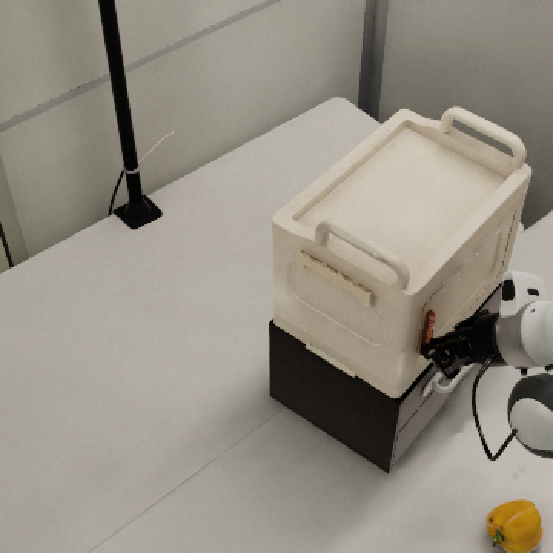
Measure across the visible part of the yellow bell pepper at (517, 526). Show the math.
True span ≈ 8.8 cm
Opposite edges: (488, 533), (540, 522)
Span in pixels = √((540 − 488)² + (533 − 522)²) = 53 px
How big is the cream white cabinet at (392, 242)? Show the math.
True span ≈ 45.2 cm
Opposite edges: (304, 343), (496, 126)
Span in pixels = √((496 − 304)² + (343 − 126)²) = 290 px
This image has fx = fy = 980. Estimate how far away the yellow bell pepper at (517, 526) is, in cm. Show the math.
Distance from the camera = focal length × true span ÷ span in pixels = 980 × 8.8 ÷ 53 = 162.7 cm
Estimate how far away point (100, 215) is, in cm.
200.4
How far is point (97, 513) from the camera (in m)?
1.551
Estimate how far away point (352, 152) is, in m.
1.518
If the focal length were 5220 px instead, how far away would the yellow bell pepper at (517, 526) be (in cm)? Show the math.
Distance from the camera = focal length × true span ÷ span in pixels = 5220 × 8.8 ÷ 53 = 866.7 cm
